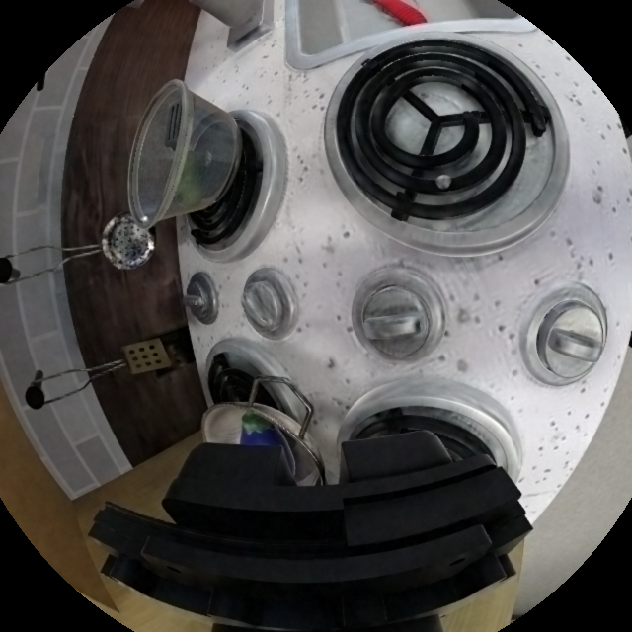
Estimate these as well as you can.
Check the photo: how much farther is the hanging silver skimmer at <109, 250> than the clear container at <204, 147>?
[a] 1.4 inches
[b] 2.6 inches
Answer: a
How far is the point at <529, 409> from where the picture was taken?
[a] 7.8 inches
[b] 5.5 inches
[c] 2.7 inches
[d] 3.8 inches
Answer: d
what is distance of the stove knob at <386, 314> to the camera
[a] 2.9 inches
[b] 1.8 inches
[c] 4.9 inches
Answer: c
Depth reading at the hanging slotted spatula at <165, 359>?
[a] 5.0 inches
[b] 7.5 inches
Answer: b
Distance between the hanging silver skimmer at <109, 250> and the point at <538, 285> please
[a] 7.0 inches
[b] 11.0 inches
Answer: b
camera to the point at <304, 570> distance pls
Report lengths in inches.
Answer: 0.8 inches
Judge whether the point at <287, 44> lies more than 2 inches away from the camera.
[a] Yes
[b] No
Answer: a
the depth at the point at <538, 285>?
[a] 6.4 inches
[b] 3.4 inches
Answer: b
